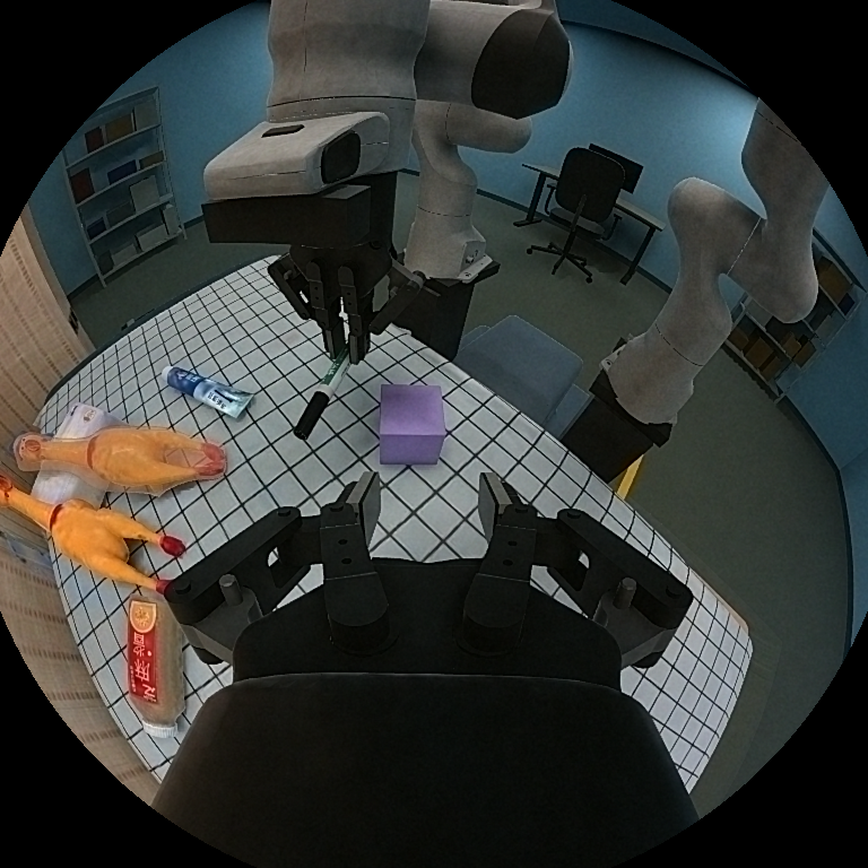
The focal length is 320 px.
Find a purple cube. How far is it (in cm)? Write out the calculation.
Pixel: (418, 419)
Edges: (413, 385), (413, 464)
Size in the image = 464 - 385 = 79 px
Physical size ≈ 9.4 cm
Distance = focal length * physical size / size in the image = 320 * 9.4 / 79 = 38.1 cm
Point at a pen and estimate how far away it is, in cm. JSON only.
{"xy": [328, 384], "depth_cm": 26.1}
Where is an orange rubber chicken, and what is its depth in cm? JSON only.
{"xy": [95, 541], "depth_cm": 19.8}
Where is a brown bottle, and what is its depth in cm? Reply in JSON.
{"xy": [149, 636], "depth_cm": 18.5}
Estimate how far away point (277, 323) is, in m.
0.51
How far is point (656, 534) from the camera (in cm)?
38.3
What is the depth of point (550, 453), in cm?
43.5
